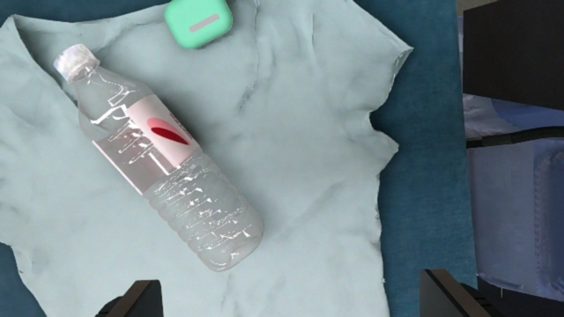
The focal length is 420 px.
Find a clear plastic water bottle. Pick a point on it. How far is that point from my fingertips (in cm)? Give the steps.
Where the fingertips would meet: at (290, 293), depth ≈ 14.6 cm
Clear plastic water bottle: at (142, 146), depth ≈ 34.5 cm
Forward = object depth − fingertip depth = 34.5 − 14.6 = 19.9 cm
Right of the fingertips ≈ -11.7 cm
Down from the fingertips ≈ -5.6 cm
Distance = √(forward² + right² + down²) = √(19.9² + (-11.7)² + (-5.6)²) = 23.8 cm
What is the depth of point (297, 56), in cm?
39.0
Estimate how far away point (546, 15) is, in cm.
49.8
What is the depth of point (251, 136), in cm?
39.8
